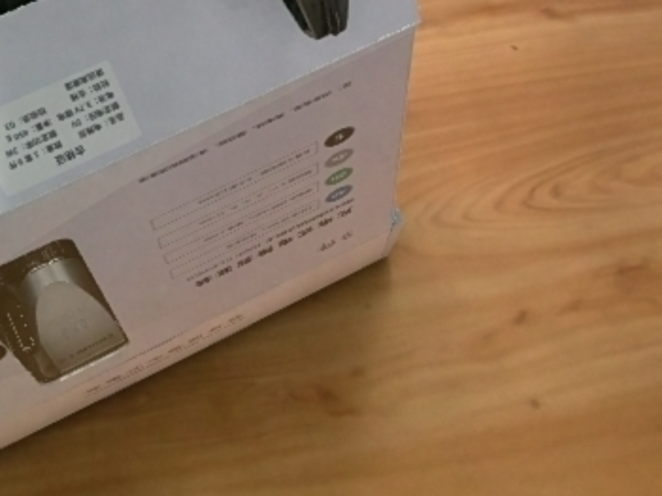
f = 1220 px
point x=121, y=464 depth (from camera)	26 in.
point x=270, y=253 z-depth	22 in.
depth at point x=657, y=474	26 in.
deeper object, point x=557, y=308 vs point x=4, y=31	Point x=557, y=308.
point x=657, y=474 ↔ point x=231, y=419 distance	9 in.
point x=231, y=419 distance from lens	26 in.
point x=604, y=91 camera distance	28 in.
